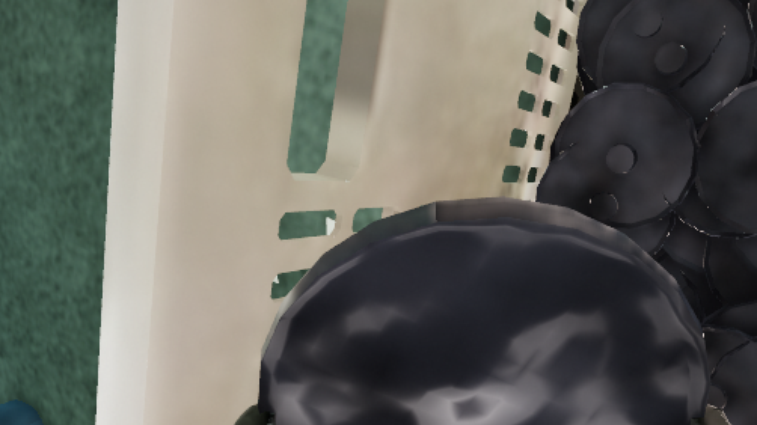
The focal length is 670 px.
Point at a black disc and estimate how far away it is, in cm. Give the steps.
Pixel: (403, 403)
Endpoints: (259, 392), (707, 360)
Size in the image = √((707 - 259)² + (392 - 360)²) = 449 px
True size ≈ 6.5 cm
Distance from the camera = focal length × true size / size in the image = 670 × 6.5 / 449 = 9.7 cm
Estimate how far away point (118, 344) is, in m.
0.146
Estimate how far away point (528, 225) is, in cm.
8.3
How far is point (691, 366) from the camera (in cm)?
9.6
